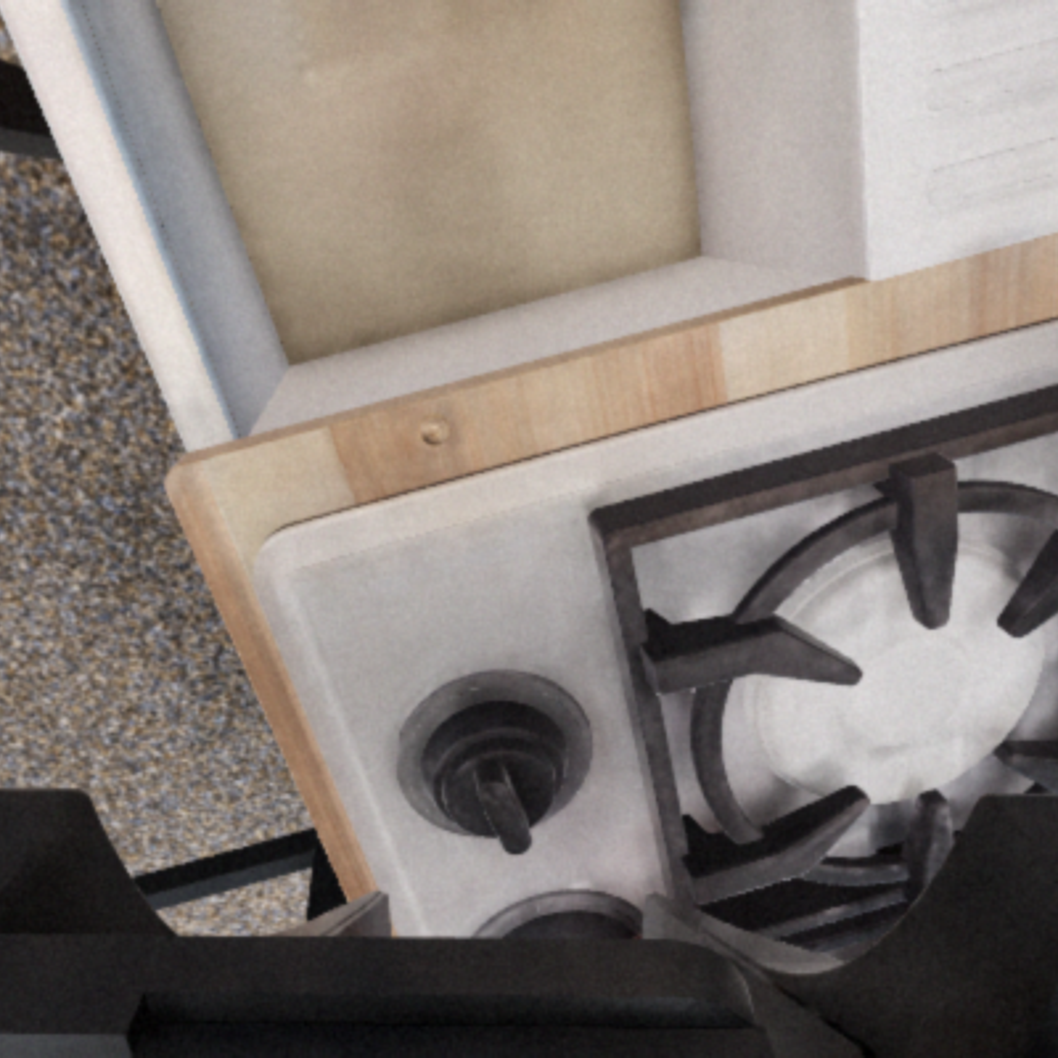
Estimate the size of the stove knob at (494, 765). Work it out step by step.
Physical span ≈ 3.3 cm
Edge pixels: (431, 732), (556, 798)
Apparent span = √((556 - 431)² + (798 - 732)²) = 141 px
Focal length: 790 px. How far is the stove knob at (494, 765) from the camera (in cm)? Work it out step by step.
Distance from the camera = focal length × physical span / apparent span = 790 × 3.3 / 141 = 18.5 cm
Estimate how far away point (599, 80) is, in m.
0.239
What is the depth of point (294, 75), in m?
0.227
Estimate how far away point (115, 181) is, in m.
0.158
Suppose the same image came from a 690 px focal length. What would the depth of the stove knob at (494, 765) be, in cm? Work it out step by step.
Distance from the camera = focal length × physical span / apparent span = 690 × 3.3 / 141 = 16.1 cm
